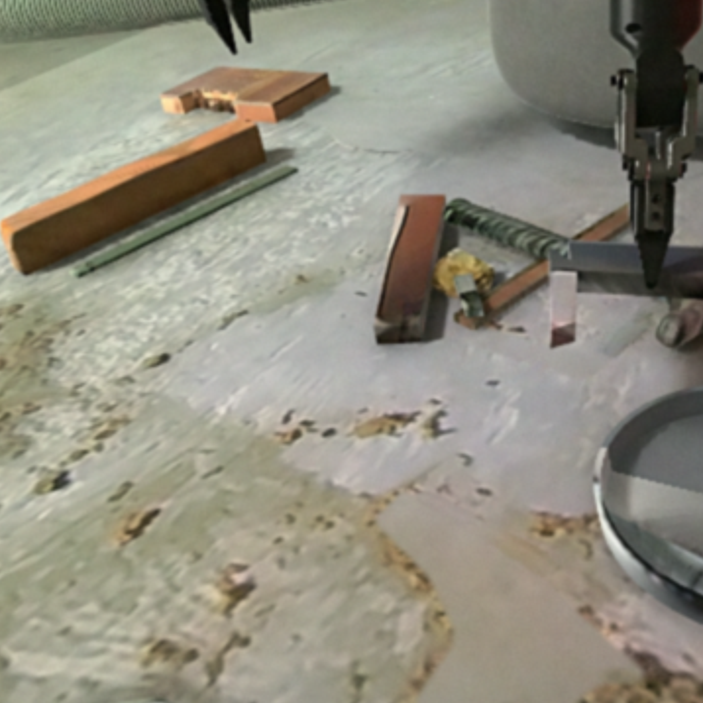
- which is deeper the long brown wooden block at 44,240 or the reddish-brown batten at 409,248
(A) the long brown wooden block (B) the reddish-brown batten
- A
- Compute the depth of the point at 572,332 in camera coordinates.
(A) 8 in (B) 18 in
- B
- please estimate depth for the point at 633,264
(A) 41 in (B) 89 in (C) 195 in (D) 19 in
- D
